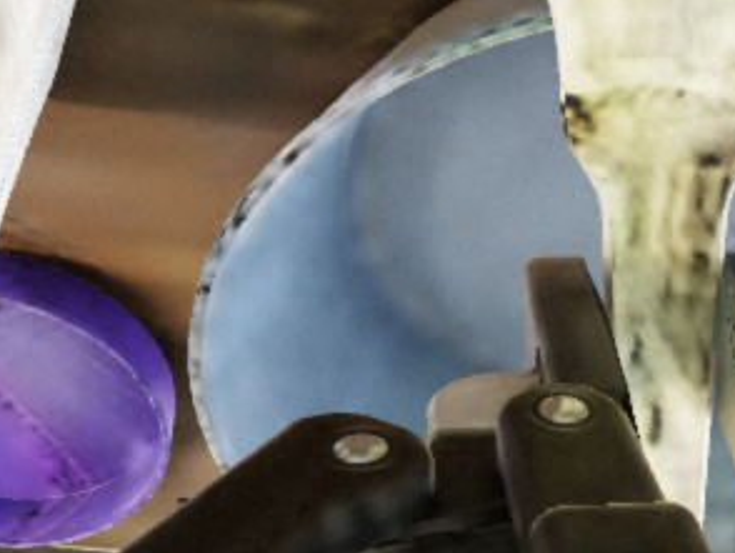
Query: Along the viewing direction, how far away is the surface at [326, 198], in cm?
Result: 30.3 cm
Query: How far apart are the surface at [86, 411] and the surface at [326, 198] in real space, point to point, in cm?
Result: 10.4 cm
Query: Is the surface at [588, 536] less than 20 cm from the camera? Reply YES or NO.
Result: YES
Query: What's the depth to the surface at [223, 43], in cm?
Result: 29.5 cm
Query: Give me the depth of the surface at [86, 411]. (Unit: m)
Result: 0.368 m
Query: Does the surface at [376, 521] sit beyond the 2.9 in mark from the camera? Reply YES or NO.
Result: YES
